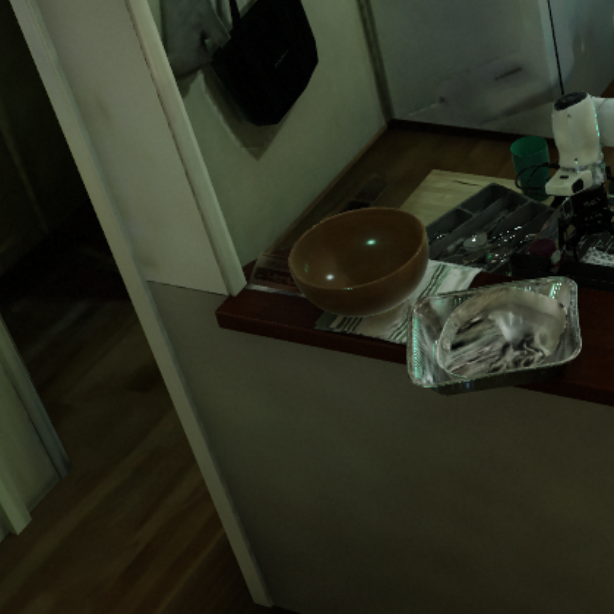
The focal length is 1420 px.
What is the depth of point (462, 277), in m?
2.848
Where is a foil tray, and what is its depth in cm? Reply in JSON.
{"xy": [431, 312], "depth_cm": 271.2}
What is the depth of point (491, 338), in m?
2.650
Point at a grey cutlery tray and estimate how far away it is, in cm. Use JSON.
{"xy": [490, 196], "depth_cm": 334.8}
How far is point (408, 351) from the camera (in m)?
2.604
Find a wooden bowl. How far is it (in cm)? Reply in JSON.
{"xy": [361, 247], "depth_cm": 292.2}
